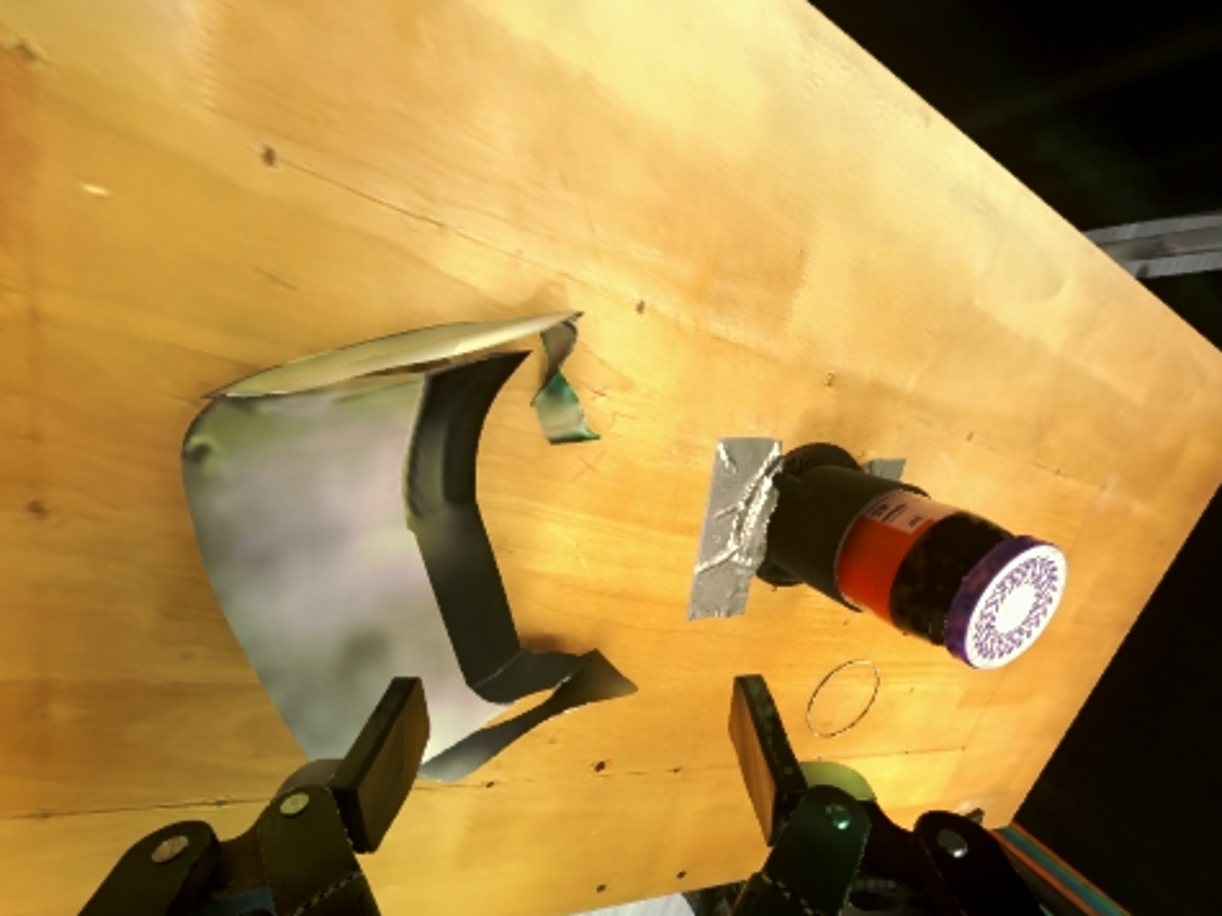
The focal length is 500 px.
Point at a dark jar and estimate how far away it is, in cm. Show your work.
Location: (904, 531)
Edge pixels: (878, 620), (950, 504)
Size in the image = √((950 − 878)² + (620 − 504)²) = 137 px
Physical size ≈ 6.8 cm
Depth = focal length × physical size / size in the image = 500 × 6.8 / 137 = 24.8 cm
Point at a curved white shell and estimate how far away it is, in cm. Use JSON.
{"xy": [379, 490], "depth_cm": 17.3}
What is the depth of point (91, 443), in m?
0.19
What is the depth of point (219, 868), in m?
0.09
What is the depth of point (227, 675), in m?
0.24
